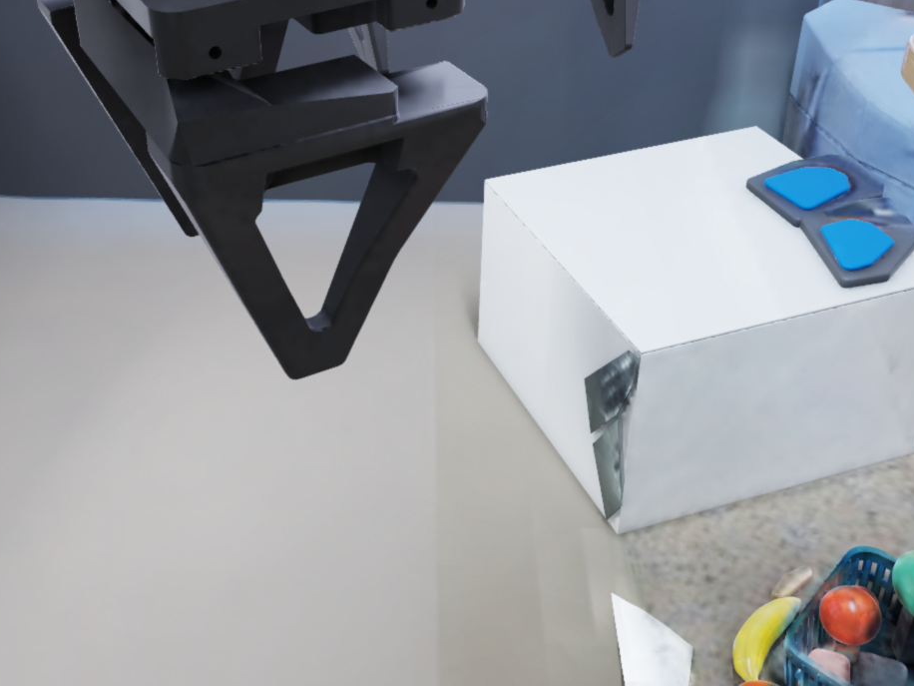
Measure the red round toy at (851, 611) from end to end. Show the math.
Real size ≈ 6.3 cm
Edge pixels: (837, 640), (863, 590)
Size in pixels = √((863 - 837)² + (640 - 590)²) = 56 px
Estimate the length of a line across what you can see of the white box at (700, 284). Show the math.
Real size ≈ 54.5 cm
Edge pixels: (672, 142), (743, 500)
Size in pixels = √((743 - 672)² + (500 - 142)²) = 365 px
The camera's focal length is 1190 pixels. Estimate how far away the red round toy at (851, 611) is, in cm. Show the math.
Depth = focal length × real size / size in pixels = 1190 × 6.3 / 56 = 133.9 cm
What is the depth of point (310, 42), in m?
2.193
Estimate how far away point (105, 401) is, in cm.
188.0
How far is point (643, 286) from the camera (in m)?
1.550
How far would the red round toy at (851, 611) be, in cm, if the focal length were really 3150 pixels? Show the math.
Depth = focal length × real size / size in pixels = 3150 × 6.3 / 56 = 354.4 cm
